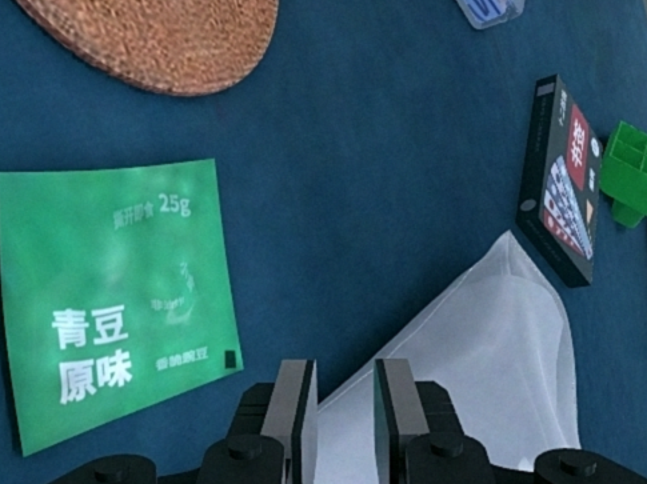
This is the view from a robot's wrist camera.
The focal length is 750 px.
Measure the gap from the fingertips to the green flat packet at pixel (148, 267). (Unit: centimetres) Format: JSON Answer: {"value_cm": 14.6}
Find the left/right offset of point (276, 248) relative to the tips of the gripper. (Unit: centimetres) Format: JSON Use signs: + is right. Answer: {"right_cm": -3.1}
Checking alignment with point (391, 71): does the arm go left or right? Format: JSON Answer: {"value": "right"}
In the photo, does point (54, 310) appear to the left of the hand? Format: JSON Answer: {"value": true}
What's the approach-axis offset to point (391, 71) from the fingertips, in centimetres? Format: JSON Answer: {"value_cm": 31.5}
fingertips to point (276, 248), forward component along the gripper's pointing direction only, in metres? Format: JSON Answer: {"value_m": 0.194}
